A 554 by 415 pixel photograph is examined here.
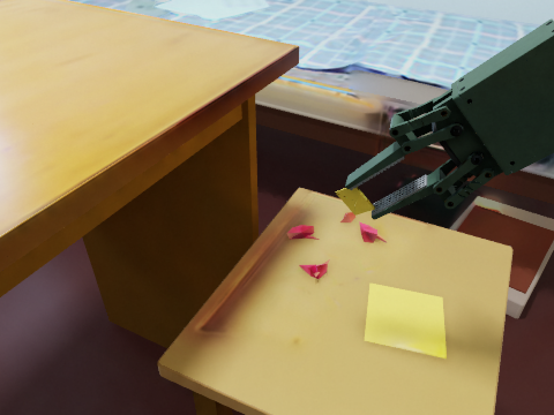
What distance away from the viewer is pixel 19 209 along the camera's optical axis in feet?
1.091

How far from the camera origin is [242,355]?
558 millimetres

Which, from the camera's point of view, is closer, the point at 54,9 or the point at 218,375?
the point at 218,375

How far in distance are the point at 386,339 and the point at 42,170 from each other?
1.384 ft

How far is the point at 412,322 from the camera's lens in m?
0.594

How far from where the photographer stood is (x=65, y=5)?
75.6 cm

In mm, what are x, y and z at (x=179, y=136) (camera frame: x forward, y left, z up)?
(445, 91, 67)

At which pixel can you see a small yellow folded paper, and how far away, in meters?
(357, 197), 0.494 meters

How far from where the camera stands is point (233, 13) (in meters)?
1.771

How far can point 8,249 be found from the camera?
31.8 centimetres

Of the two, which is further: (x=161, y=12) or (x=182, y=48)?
(x=161, y=12)

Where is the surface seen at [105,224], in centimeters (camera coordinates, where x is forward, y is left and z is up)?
(96.2, 34.4, -3.4)

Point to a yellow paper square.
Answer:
[401,316]

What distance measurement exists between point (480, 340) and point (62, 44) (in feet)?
2.120

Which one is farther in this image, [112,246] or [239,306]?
[112,246]

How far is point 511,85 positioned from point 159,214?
0.641 meters

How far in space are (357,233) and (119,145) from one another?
43.5 cm

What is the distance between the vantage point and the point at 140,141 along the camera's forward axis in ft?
1.347

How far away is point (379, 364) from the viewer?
1.792 ft
